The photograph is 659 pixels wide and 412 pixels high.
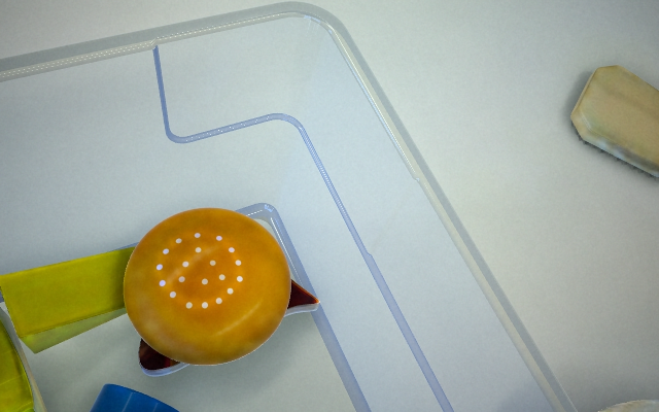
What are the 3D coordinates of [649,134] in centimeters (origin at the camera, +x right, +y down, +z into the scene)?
(19.7, -4.4, 36.4)

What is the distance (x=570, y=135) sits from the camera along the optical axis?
1.207ft

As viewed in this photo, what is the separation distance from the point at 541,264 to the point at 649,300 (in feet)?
0.204

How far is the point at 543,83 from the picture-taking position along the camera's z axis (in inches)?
15.16

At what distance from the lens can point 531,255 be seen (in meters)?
0.321

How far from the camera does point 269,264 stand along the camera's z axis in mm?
259

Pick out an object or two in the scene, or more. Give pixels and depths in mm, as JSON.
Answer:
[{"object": "yellow ramp", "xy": [67, 314], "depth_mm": 241}, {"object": "orange toy burger", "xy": [208, 313], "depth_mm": 241}]

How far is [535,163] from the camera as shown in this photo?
35.2 centimetres

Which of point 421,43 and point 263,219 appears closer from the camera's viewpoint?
point 263,219

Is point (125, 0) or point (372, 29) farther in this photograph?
point (372, 29)

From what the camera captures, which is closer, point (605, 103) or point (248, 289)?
point (248, 289)

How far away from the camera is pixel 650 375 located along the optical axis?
0.983 feet

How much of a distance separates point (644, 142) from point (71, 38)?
344mm

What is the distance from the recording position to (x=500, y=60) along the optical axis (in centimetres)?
38.9

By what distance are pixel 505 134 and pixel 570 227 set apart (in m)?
0.068

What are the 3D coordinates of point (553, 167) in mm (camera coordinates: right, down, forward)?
(134, -23, 353)

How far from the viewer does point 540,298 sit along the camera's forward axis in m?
0.310

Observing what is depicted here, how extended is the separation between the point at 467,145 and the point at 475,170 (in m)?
0.017
